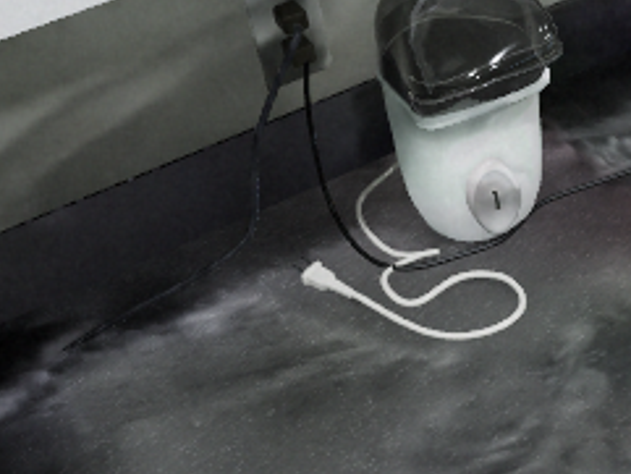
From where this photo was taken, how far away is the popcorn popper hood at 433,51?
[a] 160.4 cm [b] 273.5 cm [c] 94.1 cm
c
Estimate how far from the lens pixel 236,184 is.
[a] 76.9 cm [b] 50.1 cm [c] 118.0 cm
c
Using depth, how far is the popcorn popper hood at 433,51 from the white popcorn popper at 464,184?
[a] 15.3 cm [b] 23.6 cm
a
